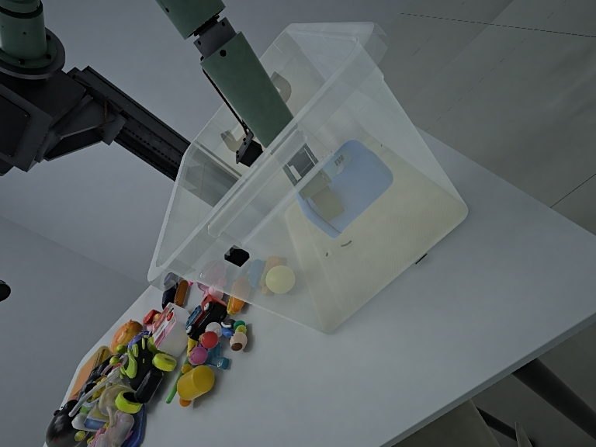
Which one is less deep in the scene, the surface at column 282, row 120 or the pink white boxy toy at pixel column 174, row 336?
=> The surface at column 282, row 120.
Which one is less deep in the scene, the clear plastic bin at pixel column 322, row 221 or the surface at column 422, row 442?
=> The clear plastic bin at pixel column 322, row 221.
Which one is less deep in the scene, the surface at column 504, row 410 or the surface at column 417, row 441?
=> The surface at column 417, row 441.
Which one is less deep in the scene, the surface at column 509, row 119 or the yellow cup toy at pixel column 188, row 382?
=> The yellow cup toy at pixel column 188, row 382.
Which one is less deep in the scene, the surface at column 291, row 425 or the surface at column 248, row 331?
=> The surface at column 291, row 425.
